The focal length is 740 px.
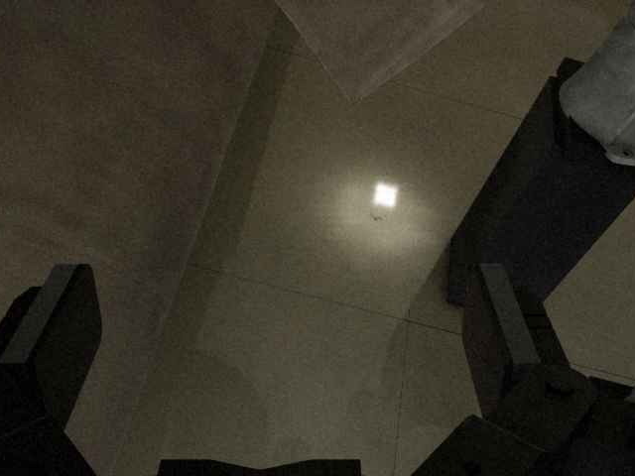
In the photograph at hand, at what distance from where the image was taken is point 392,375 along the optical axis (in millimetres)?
1155

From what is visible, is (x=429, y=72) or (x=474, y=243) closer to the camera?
(x=474, y=243)

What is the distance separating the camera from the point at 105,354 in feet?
2.245

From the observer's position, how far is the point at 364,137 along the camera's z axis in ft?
4.777

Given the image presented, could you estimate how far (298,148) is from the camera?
55.09 inches

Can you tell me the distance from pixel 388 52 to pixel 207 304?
0.560 metres

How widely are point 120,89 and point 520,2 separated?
1.325 meters

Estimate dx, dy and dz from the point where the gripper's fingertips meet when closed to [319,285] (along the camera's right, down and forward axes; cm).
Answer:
(1.3, 6.7, 104.9)

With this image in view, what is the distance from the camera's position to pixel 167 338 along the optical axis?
1.109 meters

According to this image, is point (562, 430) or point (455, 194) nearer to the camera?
point (562, 430)

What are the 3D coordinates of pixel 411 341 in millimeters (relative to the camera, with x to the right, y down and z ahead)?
(151, 167, 1200)

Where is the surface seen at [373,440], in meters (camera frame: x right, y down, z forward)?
(0.082, 0.296, 1.084)

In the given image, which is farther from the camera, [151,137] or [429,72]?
[429,72]

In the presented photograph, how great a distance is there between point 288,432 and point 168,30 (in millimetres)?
573

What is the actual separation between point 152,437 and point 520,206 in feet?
1.980

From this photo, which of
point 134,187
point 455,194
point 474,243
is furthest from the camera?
point 455,194

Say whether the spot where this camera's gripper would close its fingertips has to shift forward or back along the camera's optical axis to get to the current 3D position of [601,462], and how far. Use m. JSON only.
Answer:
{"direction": "back", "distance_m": 0.053}

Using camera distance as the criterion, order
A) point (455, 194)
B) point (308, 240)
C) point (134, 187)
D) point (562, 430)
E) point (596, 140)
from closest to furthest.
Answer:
point (562, 430), point (134, 187), point (596, 140), point (308, 240), point (455, 194)

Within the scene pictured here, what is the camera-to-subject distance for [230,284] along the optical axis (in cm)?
119.0

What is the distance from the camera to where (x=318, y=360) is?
114.3 cm

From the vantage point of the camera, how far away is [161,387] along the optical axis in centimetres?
106.2

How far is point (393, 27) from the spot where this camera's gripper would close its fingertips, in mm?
576

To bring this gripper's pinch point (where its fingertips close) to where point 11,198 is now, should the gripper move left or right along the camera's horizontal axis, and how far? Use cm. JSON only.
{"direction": "left", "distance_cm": 28.9}

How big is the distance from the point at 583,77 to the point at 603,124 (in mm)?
67

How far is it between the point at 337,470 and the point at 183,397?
985 mm

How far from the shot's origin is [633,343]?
1298 millimetres

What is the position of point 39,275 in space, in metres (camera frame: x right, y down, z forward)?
(-0.257, 0.034, 0.688)
